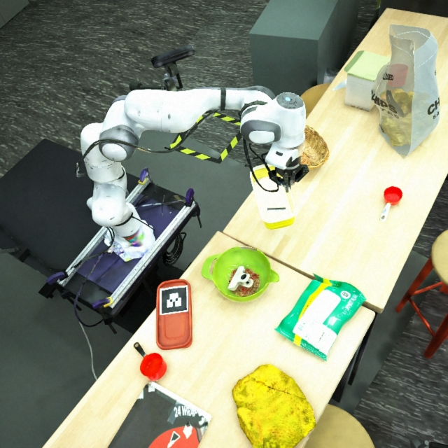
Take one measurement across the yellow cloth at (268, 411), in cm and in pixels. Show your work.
Actual size ≈ 19.1 cm
Edge pixels: (241, 429), (301, 390)
Size in the image = √((301 − 241)² + (429 − 390)²) = 72 px
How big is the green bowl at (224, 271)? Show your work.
Actual size ≈ 19.2 cm
Edge pixels: (217, 290), (262, 252)
Size in the image = √((262 − 217)² + (290 − 252)²) = 59 px
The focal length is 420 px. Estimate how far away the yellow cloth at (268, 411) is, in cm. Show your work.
Depth = focal length × actual size / size in the image = 420 × 19.1 / 72 = 111.4 cm
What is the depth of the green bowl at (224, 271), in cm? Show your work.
Depth = focal length × actual size / size in the image = 420 × 19.2 / 59 = 136.7 cm
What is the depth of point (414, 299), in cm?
224.2
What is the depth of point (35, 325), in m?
2.524
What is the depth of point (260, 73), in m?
2.842
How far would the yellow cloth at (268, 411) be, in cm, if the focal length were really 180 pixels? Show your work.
Depth = focal length × actual size / size in the image = 180 × 19.1 / 72 = 47.8 cm
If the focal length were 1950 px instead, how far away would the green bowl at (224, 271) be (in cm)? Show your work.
Depth = focal length × actual size / size in the image = 1950 × 19.2 / 59 = 634.6 cm
